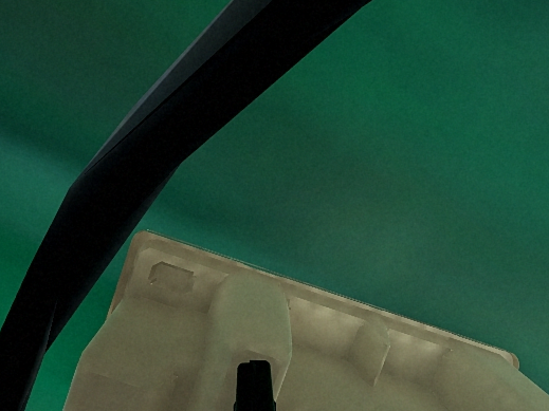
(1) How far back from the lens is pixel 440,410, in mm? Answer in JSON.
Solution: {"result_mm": 229}
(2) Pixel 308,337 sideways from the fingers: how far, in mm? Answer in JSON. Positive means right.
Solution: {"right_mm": 29}
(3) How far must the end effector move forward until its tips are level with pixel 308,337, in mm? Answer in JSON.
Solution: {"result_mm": 87}
